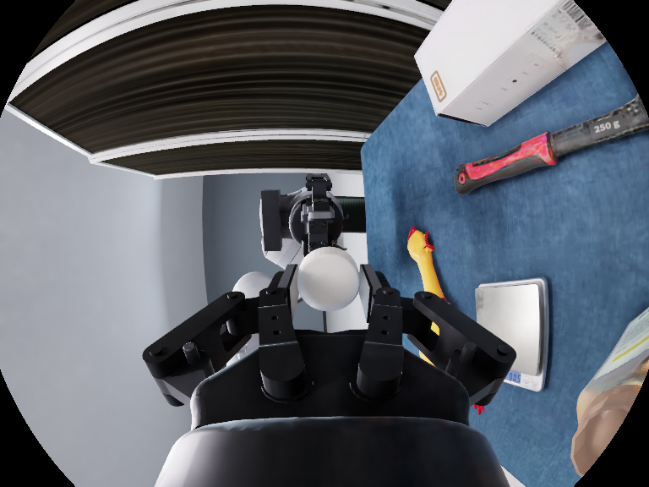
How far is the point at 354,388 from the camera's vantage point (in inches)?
2.26

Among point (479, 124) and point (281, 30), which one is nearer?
point (479, 124)

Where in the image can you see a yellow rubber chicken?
[422, 253]

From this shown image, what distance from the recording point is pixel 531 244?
7.37 inches

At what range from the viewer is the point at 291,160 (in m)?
1.049

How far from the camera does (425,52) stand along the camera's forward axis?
0.660 ft

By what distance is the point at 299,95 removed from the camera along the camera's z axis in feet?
1.664

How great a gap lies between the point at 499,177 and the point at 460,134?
11.1 cm

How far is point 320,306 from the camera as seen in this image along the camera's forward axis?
15.2 centimetres

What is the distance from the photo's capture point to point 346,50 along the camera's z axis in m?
0.351

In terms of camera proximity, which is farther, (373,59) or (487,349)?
(373,59)

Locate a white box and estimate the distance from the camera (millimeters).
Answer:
(483, 55), 128 millimeters

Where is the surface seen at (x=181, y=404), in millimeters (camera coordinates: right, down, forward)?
(-55, 62, 66)

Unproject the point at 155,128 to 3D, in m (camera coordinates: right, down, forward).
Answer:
(-0.509, -0.346, 0.536)

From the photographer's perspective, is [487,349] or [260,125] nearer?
[487,349]

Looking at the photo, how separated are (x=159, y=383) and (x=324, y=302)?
108 millimetres

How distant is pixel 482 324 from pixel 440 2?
0.479m

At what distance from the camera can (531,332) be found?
0.165 m

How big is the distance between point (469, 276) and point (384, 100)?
1.560 feet
